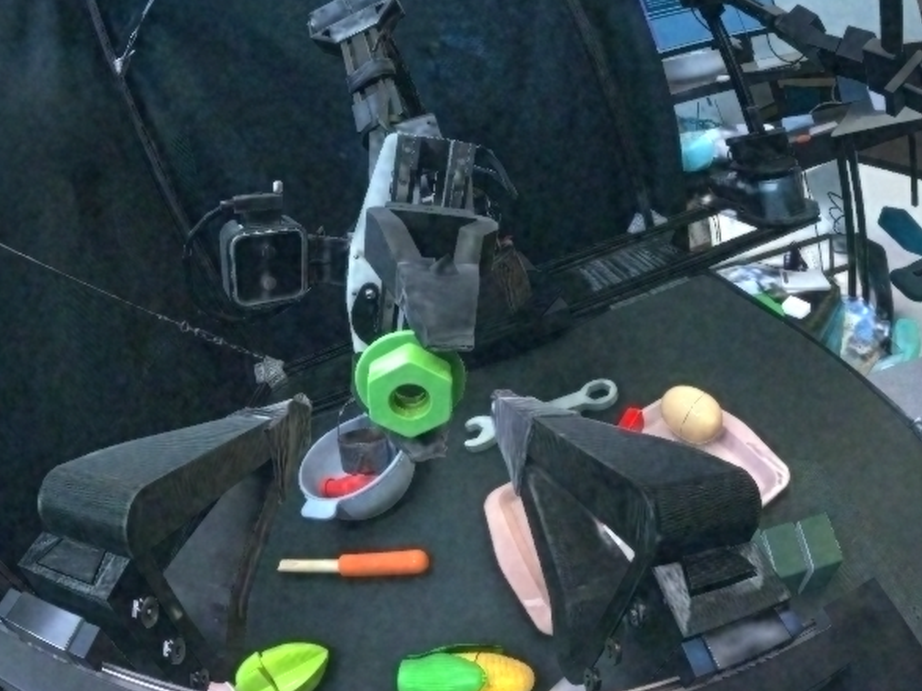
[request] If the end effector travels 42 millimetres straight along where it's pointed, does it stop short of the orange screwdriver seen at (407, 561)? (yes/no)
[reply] Yes
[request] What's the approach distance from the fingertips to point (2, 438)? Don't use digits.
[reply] Ninety-nine millimetres
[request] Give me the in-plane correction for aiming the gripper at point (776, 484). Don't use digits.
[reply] Right by two hundred fifty-five millimetres, then down by one hundred sixteen millimetres
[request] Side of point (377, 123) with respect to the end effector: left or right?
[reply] Left
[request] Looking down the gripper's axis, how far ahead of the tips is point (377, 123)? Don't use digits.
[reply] Two hundred seventy millimetres
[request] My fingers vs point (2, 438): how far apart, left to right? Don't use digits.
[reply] Left by three hundred ninety millimetres
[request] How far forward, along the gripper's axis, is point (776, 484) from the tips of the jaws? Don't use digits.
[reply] Fifty-four millimetres
